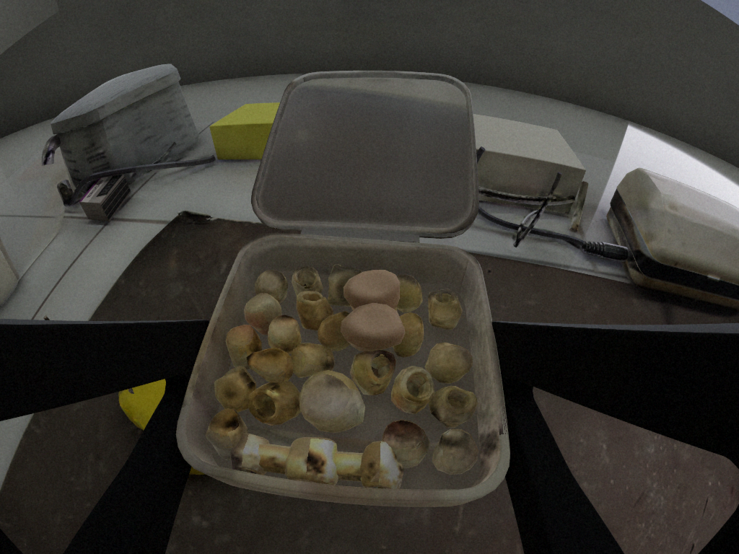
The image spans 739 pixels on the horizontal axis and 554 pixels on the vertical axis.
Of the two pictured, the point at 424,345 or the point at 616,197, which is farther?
the point at 616,197

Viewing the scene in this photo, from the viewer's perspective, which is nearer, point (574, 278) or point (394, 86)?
point (394, 86)

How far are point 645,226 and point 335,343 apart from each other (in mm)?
242

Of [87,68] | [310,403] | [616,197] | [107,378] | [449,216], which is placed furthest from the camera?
[87,68]

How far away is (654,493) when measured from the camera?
0.354ft

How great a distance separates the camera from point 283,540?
0.360ft

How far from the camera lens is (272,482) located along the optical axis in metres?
0.05

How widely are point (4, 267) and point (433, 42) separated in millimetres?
658

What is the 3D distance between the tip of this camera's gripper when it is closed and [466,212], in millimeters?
48

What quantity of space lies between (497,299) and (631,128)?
1.809 ft

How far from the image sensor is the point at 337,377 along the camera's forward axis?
6.3cm

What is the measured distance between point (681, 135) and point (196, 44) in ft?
3.31

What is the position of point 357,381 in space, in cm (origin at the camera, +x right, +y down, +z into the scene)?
(-0.2, 2.1, 6.7)

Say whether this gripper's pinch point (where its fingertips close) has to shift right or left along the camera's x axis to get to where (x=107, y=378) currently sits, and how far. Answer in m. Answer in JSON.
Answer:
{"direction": "left", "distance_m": 0.031}

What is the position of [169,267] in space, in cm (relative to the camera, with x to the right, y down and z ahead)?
(-14.0, -0.7, 21.5)

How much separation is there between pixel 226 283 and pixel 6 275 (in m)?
0.32

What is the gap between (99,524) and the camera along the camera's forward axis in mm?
34

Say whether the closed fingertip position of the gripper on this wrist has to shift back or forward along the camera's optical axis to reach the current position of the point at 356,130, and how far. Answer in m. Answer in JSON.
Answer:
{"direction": "forward", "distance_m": 0.026}

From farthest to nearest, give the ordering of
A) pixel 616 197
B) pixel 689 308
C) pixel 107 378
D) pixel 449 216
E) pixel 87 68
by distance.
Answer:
1. pixel 87 68
2. pixel 616 197
3. pixel 689 308
4. pixel 449 216
5. pixel 107 378

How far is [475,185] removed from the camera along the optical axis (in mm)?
88

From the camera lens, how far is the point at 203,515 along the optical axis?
0.372 feet

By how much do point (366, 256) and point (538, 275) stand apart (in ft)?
0.54

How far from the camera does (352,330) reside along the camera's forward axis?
0.07m

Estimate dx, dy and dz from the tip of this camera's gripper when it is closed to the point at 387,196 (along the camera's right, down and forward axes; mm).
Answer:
(9, -37, 18)

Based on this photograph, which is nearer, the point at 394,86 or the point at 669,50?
the point at 394,86

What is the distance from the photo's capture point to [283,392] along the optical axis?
0.06 m

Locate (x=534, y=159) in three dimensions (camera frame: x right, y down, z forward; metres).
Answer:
(0.125, -0.089, 0.231)
